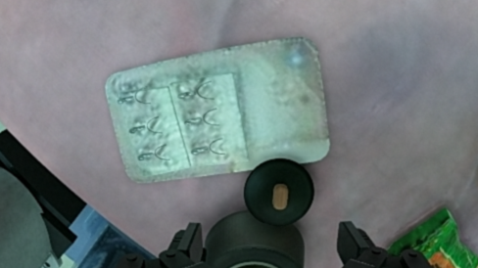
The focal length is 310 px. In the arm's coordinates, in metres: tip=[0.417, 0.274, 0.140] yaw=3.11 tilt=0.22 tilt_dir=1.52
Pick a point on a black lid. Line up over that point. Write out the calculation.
Black lid: pixel (277, 188)
Spot straight below the gripper: (266, 181)
Offset right in the picture ≈ 0.008 m
Offset up in the picture ≈ -0.001 m
Picture right, in the arm's axes = (cos(yaw), sin(yaw)) = (cos(3.11), sin(3.11)) = (-1.000, 0.032)
Picture up, in the arm's axes = (-sin(yaw), cos(yaw)) = (-0.032, -1.000)
Move = offset right × picture right + offset up × picture up = 0.008 × (-1.000, 0.032) + (-0.001) × (-0.032, -1.000) = (-0.008, 0.001) m
New position = tip + move = (0.417, 0.274) + (-0.008, 0.001) = (0.409, 0.275) m
Length of the move = √((-0.008)² + 0.001²) = 0.008 m
Lined up to begin with (within 0.02 m)? 0.008 < 0.02, so yes
